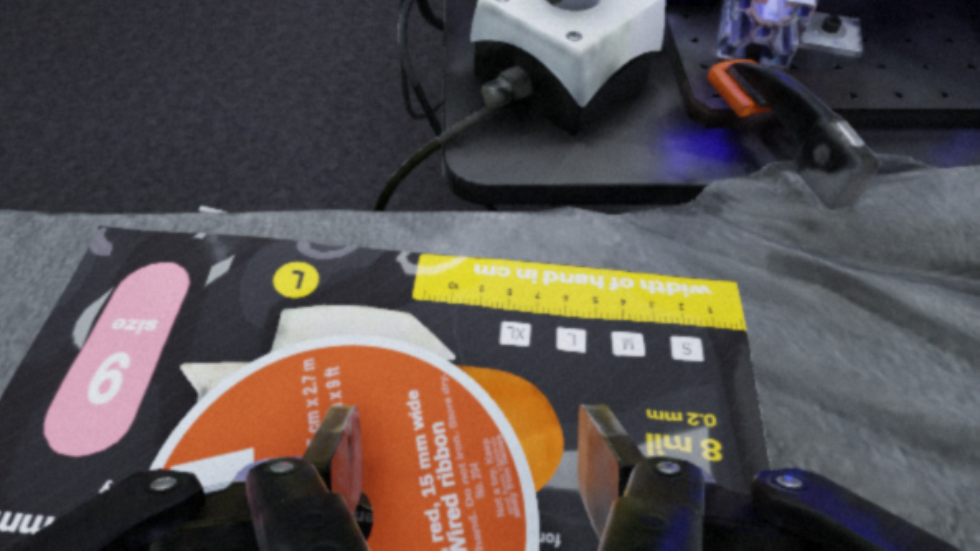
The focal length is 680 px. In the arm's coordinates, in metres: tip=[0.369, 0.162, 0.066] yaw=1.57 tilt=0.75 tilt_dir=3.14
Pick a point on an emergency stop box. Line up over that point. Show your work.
Emergency stop box: pixel (543, 30)
Spot straight below the gripper: (468, 449)
Error right in the picture ≈ 0.042 m
Error up in the picture ≈ 0.230 m
Picture right, in the arm's axes = (cos(yaw), sin(yaw)) = (cos(1.57), sin(1.57)) = (0.001, 1.000)
Picture up, in the arm's axes = (-sin(yaw), cos(yaw)) = (-1.000, 0.001)
Move = error right × picture right + error up × picture up = 0.042 × (0.001, 1.000) + 0.230 × (-1.000, 0.001) = (-0.230, 0.042) m
New position = tip + move = (0.369, 0.162) + (-0.230, 0.042) = (0.139, 0.204) m
Distance to move = √((-0.230)² + 0.042²) = 0.234 m
Lined up already (within 0.02 m)? 0.234 ≥ 0.02, so no
